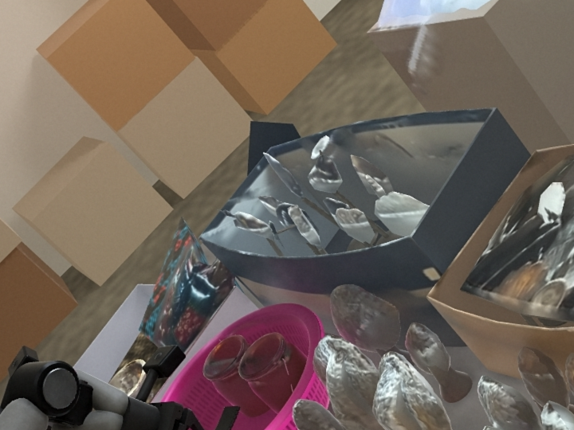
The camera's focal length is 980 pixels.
The range from the camera to the spot at pixel [233, 371] is 1.35 m.
The range from the camera to the black notched strip @ [223, 428] is 1.30 m.
The range from the camera to the spot at pixel [346, 245] is 1.59 m.
The range from the camera to the spot at pixel [565, 295] is 0.99 m.
